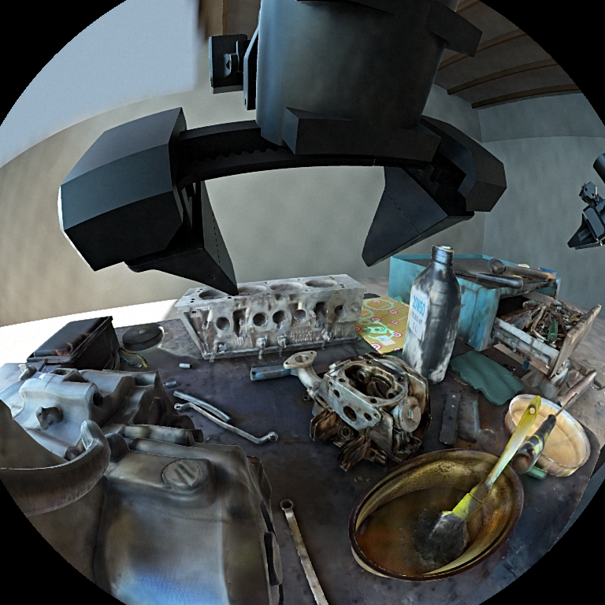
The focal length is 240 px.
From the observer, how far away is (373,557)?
0.393 feet

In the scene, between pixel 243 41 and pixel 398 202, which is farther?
pixel 398 202

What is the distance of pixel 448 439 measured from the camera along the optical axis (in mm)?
239

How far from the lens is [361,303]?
1.586 ft

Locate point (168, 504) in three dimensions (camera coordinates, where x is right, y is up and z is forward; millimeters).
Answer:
(-56, -85, 64)

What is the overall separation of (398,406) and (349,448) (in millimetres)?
69

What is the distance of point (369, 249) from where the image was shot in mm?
152

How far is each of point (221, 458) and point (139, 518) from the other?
0.183 feet

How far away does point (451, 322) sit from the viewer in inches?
12.27

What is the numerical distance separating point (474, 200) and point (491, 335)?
528 millimetres

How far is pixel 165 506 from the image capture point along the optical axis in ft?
0.207

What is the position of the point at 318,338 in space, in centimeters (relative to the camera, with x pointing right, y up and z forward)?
(3.4, -7.5, 50.0)

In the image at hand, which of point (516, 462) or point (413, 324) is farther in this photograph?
point (413, 324)

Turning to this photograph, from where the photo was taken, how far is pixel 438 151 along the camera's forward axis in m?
0.086

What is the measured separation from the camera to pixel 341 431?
0.261 metres

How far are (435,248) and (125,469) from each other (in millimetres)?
400

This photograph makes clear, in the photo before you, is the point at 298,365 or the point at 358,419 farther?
the point at 298,365
